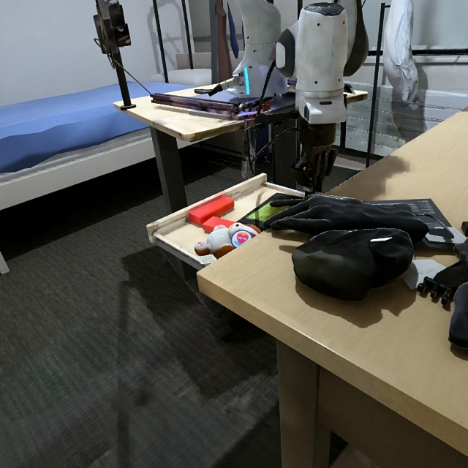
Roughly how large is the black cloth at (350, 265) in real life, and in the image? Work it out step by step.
True size ≈ 13.1 cm
Edge pixels: (293, 268), (410, 262)
Size in pixels = √((410 − 293)² + (268 − 262)²) = 117 px
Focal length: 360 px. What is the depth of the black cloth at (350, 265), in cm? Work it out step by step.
Depth = focal length × true size / size in pixels = 360 × 13.1 / 117 = 40.3 cm
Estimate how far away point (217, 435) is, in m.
1.077
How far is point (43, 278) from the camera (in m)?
1.881
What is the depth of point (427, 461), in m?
0.356
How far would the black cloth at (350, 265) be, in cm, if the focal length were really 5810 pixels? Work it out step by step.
Depth = focal length × true size / size in pixels = 5810 × 13.1 / 117 = 650.5 cm
